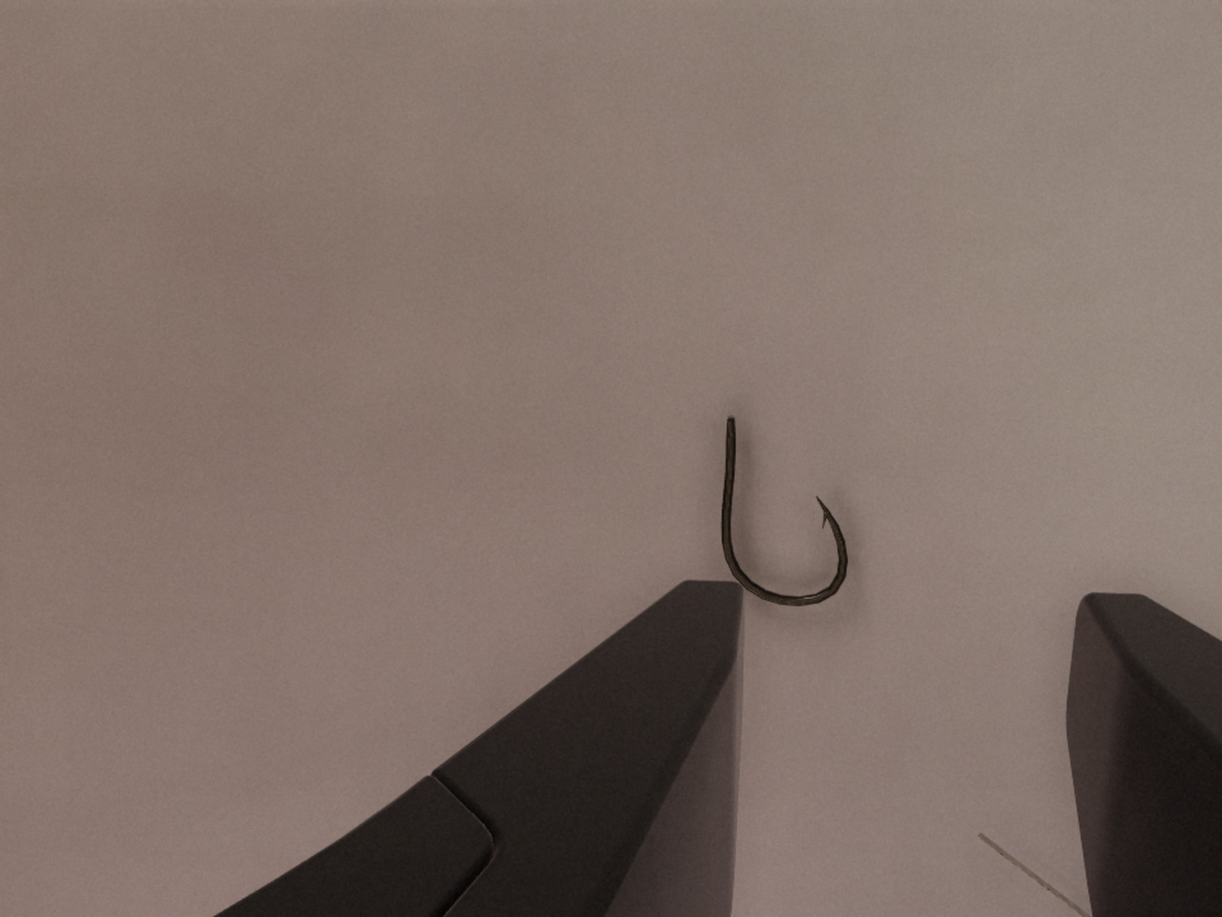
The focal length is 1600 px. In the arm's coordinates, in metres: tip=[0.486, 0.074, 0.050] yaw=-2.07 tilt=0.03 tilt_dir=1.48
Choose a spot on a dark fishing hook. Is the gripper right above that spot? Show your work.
Dark fishing hook: at (755, 590)
Going straight down, the gripper lands at: (893, 470)
Error right in the picture ≈ -0.011 m
Error up in the picture ≈ -0.011 m
Picture right, in the arm's axes = (cos(yaw), sin(yaw)) = (cos(-2.07), sin(-2.07)) = (-0.479, -0.878)
Picture up, in the arm's axes = (-sin(yaw), cos(yaw)) = (0.878, -0.479)
Move = error right × picture right + error up × picture up = -0.011 × (-0.479, -0.878) + (-0.011) × (0.878, -0.479) = (-0.004, 0.015) m
Target = tip + move = (0.486, 0.074) + (-0.004, 0.015) = (0.482, 0.089) m
Distance to move = √((-0.004)² + 0.015²) = 0.016 m
Lined up (within 0.02 m)? 0.016 < 0.02, so yes
